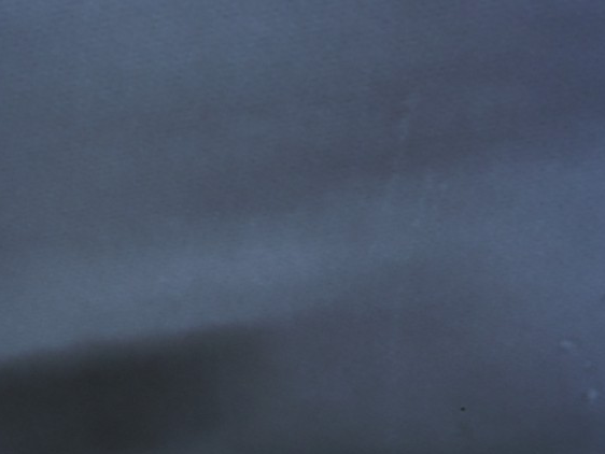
Depth reading at the spot at pixel (170, 30) (millimeters)? Digits only.
=> 118
Tell me the distance between the camera and the spot at pixel (497, 277). Report lengths in millimeters. Digits only.
=> 142
Estimate the distance from the camera to the spot at pixel (573, 84). Report lengths in millimeters. Digits only.
=> 123
How far away from the viewer does the spot at pixel (458, 124) sit (millimeters)? Digits only.
=> 126
Am I right that the spot at pixel (474, 429) is closer to the camera than the spot at pixel (507, 220), or not?
=> No
I'd like the distance from the camera to the spot at pixel (382, 54). Report lengths in millimeters. Digits only.
=> 120
